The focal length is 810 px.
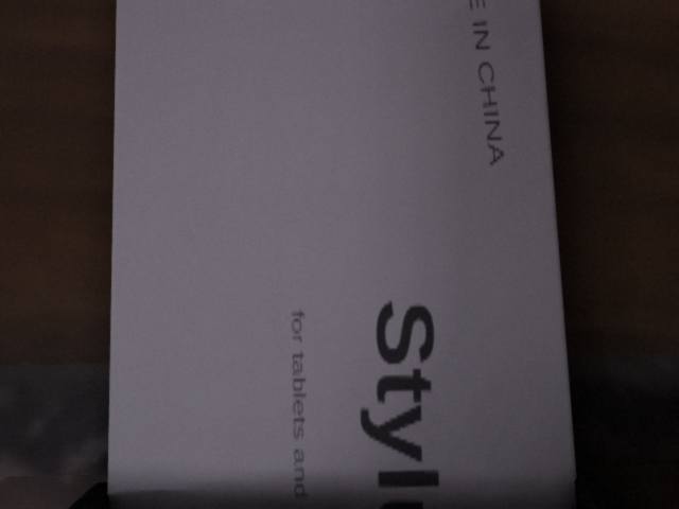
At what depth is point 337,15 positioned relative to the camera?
0.110 metres

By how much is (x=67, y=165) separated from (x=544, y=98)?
79mm

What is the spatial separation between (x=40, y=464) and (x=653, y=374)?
100 mm

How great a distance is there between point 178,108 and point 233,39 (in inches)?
0.48

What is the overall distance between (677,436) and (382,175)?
0.223 feet

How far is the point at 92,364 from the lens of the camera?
0.132m

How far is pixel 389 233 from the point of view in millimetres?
105

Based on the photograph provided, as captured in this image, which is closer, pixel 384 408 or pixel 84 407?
pixel 384 408

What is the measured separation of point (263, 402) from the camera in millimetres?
101

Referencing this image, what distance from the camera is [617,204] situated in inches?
5.44

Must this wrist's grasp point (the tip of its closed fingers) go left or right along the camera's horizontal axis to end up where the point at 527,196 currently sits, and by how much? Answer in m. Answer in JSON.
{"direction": "right", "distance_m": 0.024}

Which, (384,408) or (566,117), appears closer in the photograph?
(384,408)

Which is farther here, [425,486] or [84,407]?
[84,407]

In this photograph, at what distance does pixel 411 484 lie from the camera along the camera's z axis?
3.93 inches

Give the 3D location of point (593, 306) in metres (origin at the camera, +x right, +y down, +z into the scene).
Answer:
(0.042, 0.009, 0.135)

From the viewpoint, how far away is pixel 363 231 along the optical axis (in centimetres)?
10.5

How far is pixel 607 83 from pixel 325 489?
0.286 feet

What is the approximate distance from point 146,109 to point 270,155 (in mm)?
17

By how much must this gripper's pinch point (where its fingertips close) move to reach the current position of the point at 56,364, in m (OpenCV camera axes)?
(-0.046, -0.016, 0.023)

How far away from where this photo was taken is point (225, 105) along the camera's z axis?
108 millimetres

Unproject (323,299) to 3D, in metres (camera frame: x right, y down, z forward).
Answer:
(-0.002, 0.006, 0.104)

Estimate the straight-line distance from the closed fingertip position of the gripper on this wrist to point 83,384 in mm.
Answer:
49

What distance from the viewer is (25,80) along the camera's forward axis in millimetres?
140

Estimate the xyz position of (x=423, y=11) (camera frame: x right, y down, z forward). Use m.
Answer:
(0.011, -0.033, 0.111)
